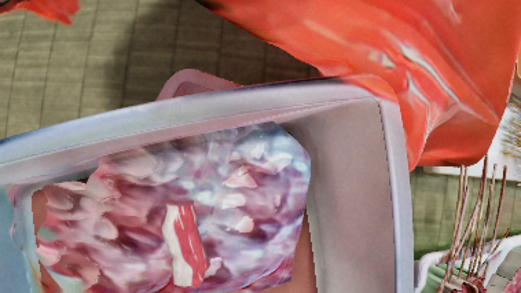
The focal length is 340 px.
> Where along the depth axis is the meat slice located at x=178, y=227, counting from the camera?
Approximately 18.5 cm.
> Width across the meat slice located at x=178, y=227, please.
Approximately 2.0 cm.
